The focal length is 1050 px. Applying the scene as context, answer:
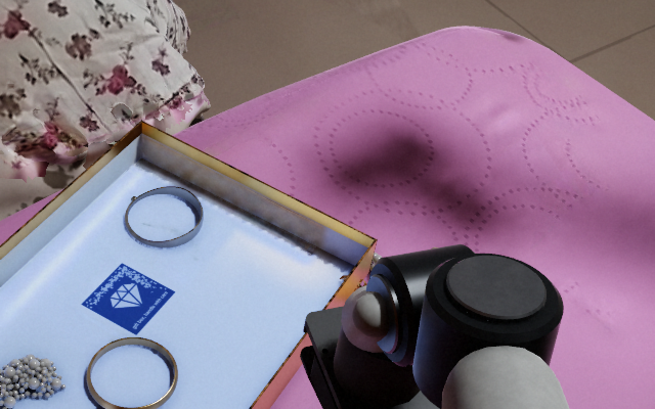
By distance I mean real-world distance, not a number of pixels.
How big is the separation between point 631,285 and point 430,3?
4.553 feet

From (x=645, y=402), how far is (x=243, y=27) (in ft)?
4.581

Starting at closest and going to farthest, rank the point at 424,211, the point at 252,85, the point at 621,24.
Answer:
the point at 424,211 → the point at 252,85 → the point at 621,24

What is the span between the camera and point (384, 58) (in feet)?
3.594

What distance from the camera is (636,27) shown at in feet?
7.375

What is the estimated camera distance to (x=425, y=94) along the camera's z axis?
3.454ft

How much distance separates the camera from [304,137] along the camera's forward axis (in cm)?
98.2

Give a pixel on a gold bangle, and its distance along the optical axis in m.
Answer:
(169, 395), 0.755 m

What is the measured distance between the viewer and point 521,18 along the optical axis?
2.209 metres

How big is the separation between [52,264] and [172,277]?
0.095m

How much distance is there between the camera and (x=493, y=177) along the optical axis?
0.980m

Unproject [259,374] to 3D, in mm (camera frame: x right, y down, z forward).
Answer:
(-51, 128, 786)

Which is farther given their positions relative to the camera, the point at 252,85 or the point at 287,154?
the point at 252,85

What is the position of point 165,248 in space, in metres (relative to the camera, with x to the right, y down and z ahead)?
(-0.133, 0.037, 0.860)

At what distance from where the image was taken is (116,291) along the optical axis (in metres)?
0.822

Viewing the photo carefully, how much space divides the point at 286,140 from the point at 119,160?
0.536 ft

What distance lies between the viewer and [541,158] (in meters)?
1.008

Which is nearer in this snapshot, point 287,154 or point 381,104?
point 287,154

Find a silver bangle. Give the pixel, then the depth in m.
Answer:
(193, 199), 0.893 m
